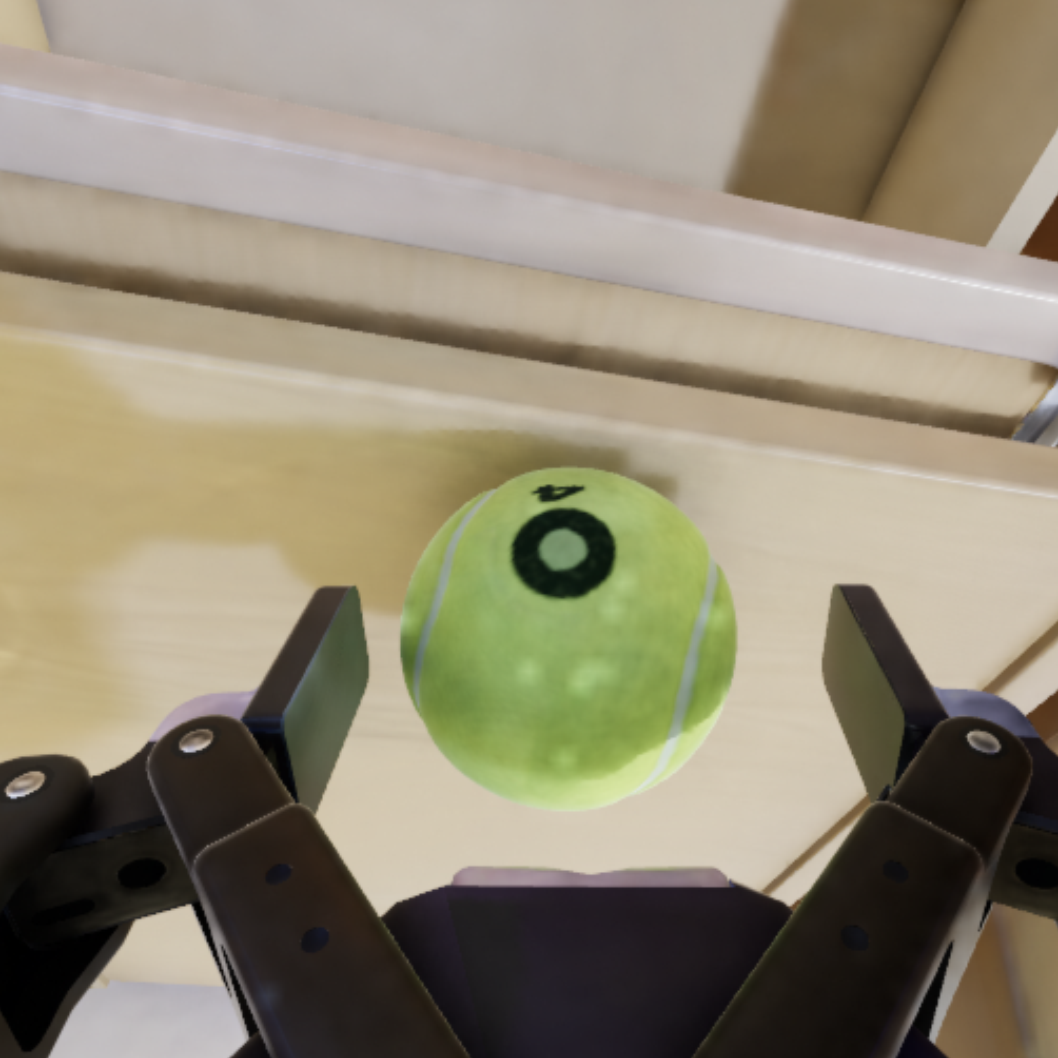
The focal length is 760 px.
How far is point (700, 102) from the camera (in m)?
0.28
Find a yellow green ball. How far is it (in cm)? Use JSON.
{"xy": [612, 675], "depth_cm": 12.2}
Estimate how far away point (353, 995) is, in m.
0.06
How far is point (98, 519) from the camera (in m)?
0.18
